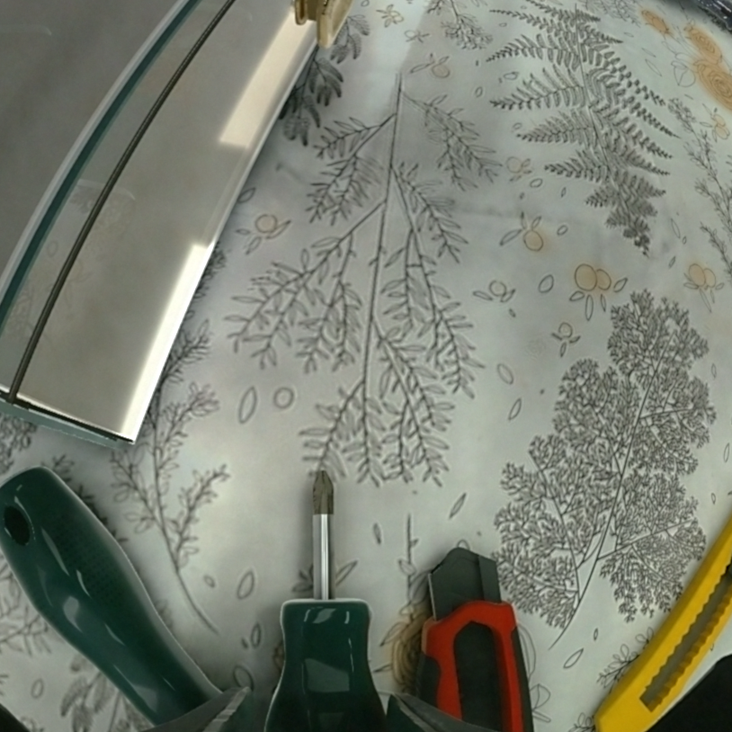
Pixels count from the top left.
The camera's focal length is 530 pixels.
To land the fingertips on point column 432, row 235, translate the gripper 4.1 centimetres right, 9.9 centimetres up and 10.1 centimetres forward.
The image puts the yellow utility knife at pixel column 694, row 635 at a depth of 14.3 centimetres.
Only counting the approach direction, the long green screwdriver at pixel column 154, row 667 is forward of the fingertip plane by 0.8 centimetres.
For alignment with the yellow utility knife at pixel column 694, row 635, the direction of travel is right.
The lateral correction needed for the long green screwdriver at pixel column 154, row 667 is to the left.
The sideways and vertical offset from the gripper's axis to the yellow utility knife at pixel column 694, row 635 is 13.7 centimetres right and 2.3 centimetres down.
